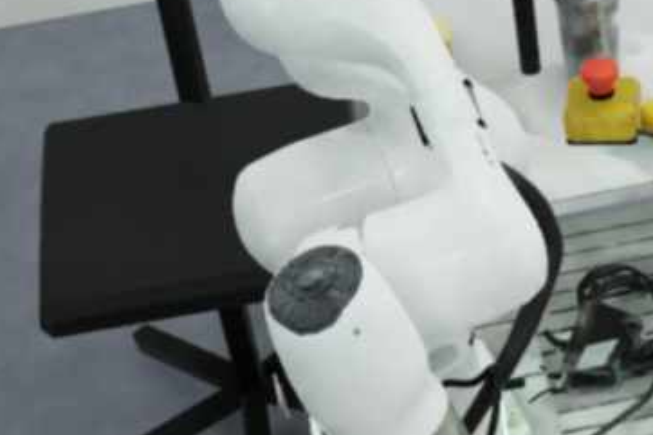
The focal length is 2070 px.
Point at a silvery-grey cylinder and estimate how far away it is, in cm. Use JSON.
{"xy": [588, 20], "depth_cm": 215.6}
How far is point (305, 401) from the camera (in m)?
1.369
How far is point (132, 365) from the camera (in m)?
3.326
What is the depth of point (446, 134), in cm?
141.8
